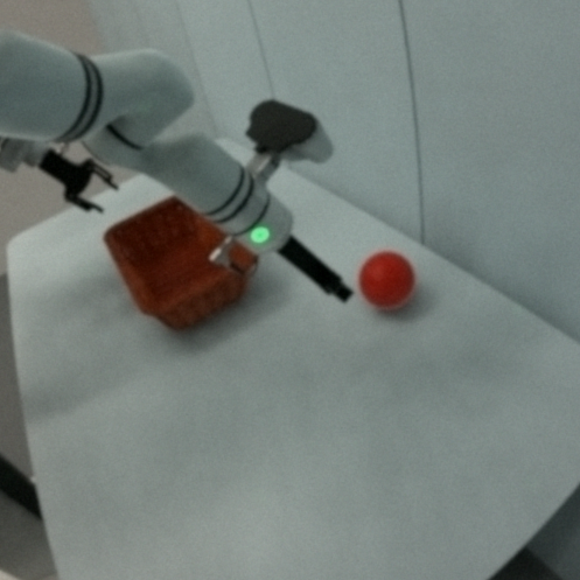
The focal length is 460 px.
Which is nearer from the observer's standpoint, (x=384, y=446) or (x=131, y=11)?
(x=384, y=446)

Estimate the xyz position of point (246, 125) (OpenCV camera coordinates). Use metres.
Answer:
(-0.106, -0.414, 1.117)

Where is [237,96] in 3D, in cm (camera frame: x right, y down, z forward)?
(-12.4, -47.6, 106.9)

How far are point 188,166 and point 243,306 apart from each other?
420 millimetres

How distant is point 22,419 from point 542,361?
174.5 centimetres

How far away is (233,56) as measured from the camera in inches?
38.07

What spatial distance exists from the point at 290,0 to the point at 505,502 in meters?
0.80

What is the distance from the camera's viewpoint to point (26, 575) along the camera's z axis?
74.1cm

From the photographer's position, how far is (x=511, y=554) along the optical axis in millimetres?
390

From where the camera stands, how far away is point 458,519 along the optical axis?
435 mm

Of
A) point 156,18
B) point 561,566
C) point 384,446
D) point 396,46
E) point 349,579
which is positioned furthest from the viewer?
point 156,18

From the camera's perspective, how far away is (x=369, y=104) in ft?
2.26

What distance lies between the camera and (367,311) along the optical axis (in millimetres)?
685

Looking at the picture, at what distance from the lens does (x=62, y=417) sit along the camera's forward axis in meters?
0.62

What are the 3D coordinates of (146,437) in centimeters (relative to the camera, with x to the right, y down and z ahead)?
(-18.6, 20.2, 58.4)

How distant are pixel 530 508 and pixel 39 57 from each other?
572 millimetres

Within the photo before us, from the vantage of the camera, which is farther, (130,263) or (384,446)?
(130,263)

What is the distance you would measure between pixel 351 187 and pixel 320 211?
79 mm

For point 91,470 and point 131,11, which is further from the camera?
point 131,11

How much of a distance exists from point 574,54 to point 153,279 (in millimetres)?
746

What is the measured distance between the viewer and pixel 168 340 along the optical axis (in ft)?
2.35

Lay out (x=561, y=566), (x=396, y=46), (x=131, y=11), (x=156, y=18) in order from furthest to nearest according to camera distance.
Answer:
1. (x=131, y=11)
2. (x=156, y=18)
3. (x=561, y=566)
4. (x=396, y=46)

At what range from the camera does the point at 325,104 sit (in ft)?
2.59
